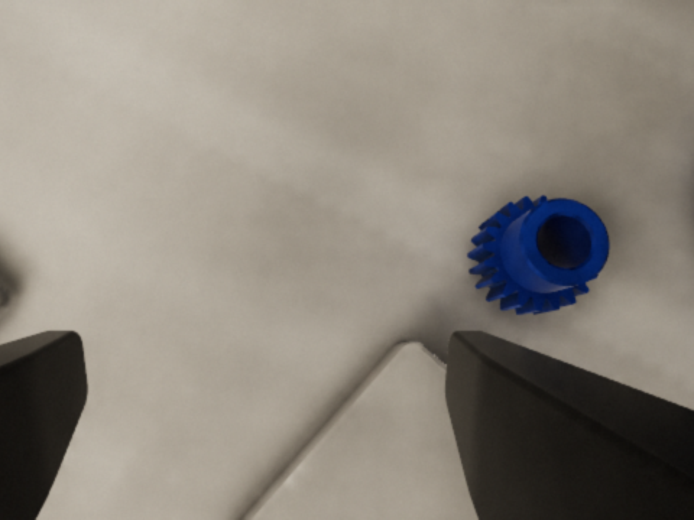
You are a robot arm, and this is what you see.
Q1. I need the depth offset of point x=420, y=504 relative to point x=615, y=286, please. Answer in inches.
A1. -0.9

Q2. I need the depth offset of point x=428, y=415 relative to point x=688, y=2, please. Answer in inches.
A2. -1.3

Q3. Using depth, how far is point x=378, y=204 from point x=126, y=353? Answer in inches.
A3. 2.4

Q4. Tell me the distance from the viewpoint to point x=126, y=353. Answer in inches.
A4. 4.4

